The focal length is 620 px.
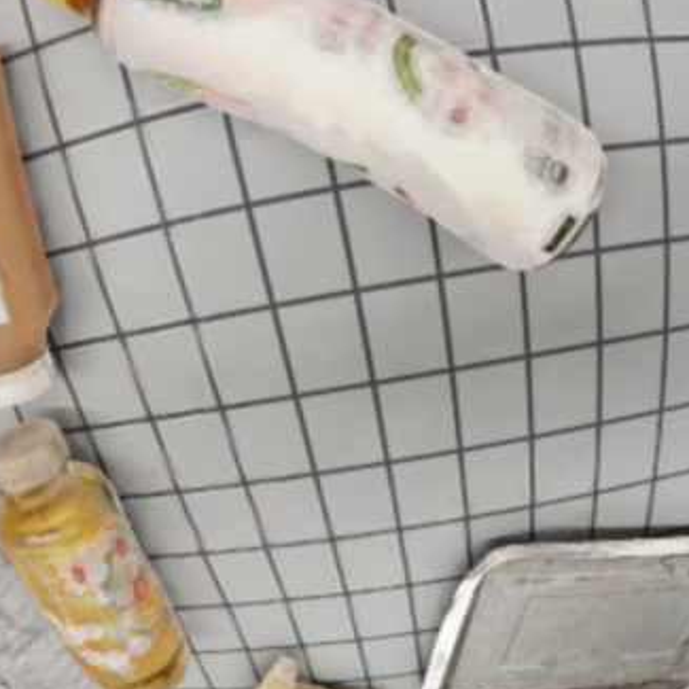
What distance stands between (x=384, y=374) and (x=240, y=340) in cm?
7.1

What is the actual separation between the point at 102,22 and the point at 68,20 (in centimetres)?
6.7

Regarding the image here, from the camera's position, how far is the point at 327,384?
300 millimetres

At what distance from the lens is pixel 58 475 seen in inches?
10.65

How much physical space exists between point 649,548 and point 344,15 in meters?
0.325

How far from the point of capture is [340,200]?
0.263 m

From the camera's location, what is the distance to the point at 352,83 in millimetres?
186

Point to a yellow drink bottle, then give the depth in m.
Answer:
(126,603), 0.290 m

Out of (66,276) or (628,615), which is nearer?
(66,276)

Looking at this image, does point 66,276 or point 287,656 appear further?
point 287,656

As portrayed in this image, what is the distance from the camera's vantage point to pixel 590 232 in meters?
0.270

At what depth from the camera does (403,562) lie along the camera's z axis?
13.76 inches

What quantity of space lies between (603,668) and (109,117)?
18.83 inches

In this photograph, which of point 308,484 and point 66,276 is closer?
point 66,276

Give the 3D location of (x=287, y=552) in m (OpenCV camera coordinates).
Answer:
(-0.032, 0.120, 0.345)

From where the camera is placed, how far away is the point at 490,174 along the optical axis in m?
0.198

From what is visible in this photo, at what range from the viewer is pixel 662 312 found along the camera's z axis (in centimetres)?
28.7

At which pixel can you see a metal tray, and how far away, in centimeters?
(550,596), 36.0 centimeters

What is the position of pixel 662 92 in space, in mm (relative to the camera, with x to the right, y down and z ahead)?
(146, -114, 243)
